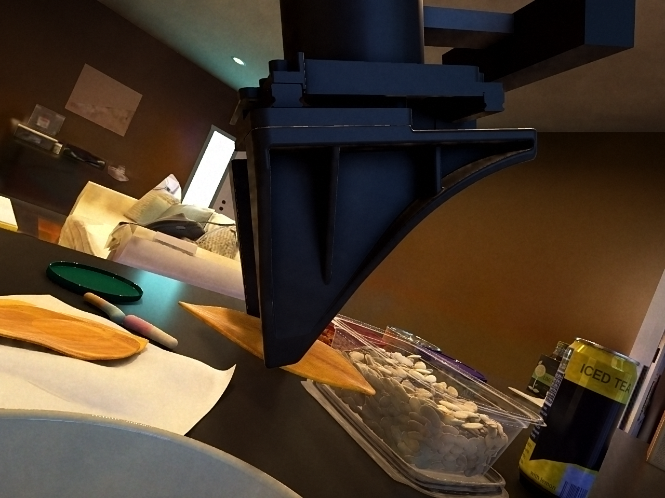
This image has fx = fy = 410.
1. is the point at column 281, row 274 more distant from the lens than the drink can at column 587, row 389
no
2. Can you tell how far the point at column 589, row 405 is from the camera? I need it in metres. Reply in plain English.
Close to 0.345m.
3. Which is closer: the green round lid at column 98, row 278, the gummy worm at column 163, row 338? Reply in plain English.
The gummy worm, I think.
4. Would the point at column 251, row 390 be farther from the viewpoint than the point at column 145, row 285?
no
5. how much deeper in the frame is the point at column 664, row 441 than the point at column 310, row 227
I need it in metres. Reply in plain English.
The gap is 0.673m.
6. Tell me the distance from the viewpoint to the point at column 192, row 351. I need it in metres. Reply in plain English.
That's 0.345m.
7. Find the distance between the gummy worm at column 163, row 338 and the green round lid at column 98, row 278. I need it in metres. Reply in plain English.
approx 0.154m
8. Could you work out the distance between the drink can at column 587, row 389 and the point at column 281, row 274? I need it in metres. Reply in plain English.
Close to 0.335m.
